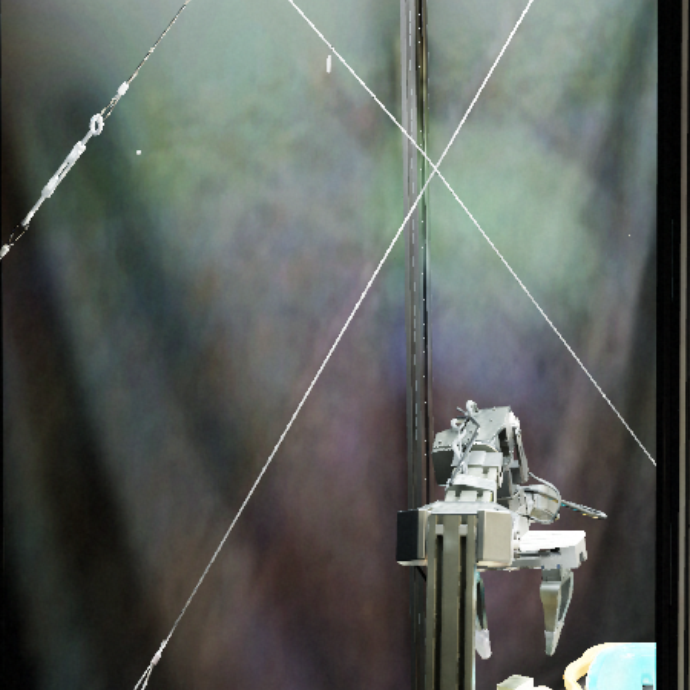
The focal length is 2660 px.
Report the depth value at the spot at pixel (379, 446). 2.73 m
Report the depth value at the spot at pixel (342, 558). 2.72 m
Report the depth value at the spot at pixel (252, 368). 2.58 m
